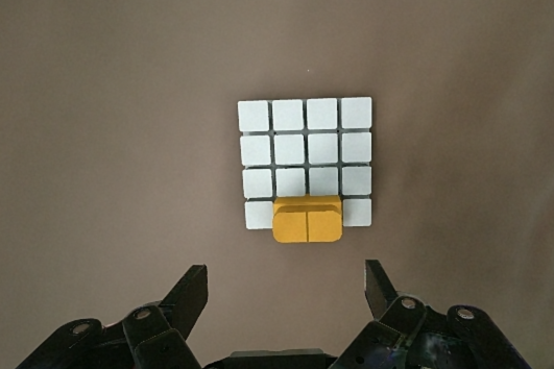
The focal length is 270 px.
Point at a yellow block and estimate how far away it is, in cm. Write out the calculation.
Pixel: (323, 225)
Endpoints: (272, 219), (342, 217)
Size in the image = √((342 - 272)² + (219 - 217)²) = 70 px
Actual size ≈ 5.9 cm
Depth = focal length × actual size / size in the image = 270 × 5.9 / 70 = 22.8 cm
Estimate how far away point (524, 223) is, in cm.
29.3
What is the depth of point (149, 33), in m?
0.265
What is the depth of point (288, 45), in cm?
26.6
